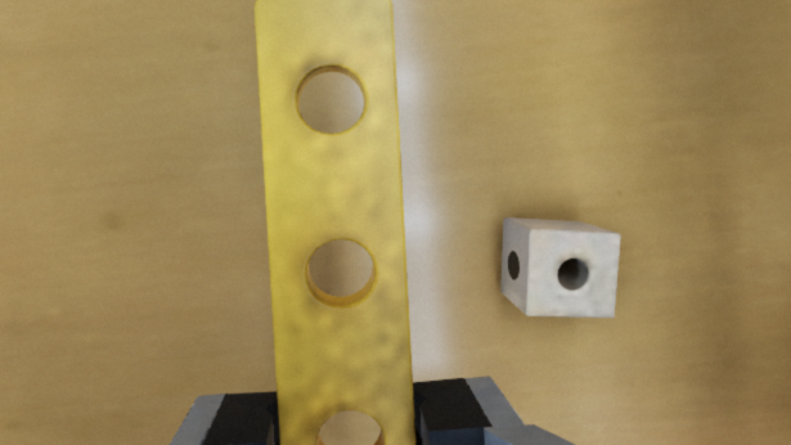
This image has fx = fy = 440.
> In the wrist camera image, does the gripper need to move up or down to point straight at the white block?
Up
> For alignment with the white block, is a left correction of the hand required? (Y/N)
N
